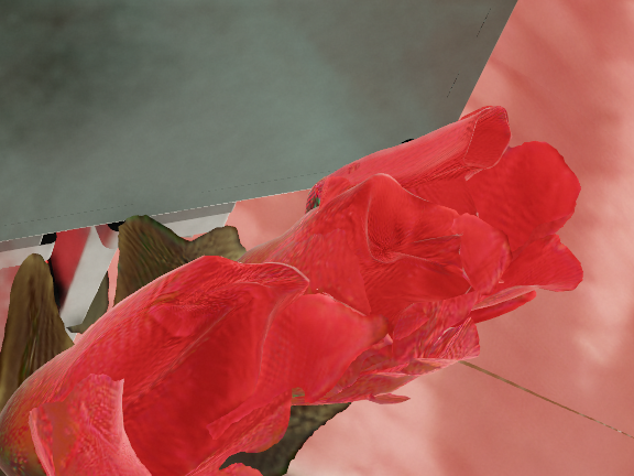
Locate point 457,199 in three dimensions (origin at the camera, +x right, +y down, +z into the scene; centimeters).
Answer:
(2.4, -0.7, 52.6)

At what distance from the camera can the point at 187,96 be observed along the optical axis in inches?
22.47

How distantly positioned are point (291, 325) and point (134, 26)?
0.078 m

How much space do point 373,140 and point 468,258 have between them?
10.2cm

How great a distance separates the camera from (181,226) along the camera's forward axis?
0.616 metres

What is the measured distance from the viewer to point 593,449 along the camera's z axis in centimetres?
77.4

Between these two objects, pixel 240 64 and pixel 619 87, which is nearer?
pixel 240 64

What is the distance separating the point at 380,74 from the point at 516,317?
0.595 ft

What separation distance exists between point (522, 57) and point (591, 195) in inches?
1.47

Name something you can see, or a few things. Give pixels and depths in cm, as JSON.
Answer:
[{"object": "red rose", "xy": [170, 411], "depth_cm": 49.7}]

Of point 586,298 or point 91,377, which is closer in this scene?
point 91,377

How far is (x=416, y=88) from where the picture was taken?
23.62 inches

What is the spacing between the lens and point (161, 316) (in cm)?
47.7

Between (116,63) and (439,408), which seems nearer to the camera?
(116,63)

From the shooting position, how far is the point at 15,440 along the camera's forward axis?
499 millimetres

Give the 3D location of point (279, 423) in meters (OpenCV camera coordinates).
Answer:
(-0.006, 0.030, 0.495)

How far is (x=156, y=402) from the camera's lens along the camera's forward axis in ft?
1.625

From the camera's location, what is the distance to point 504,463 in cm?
79.2
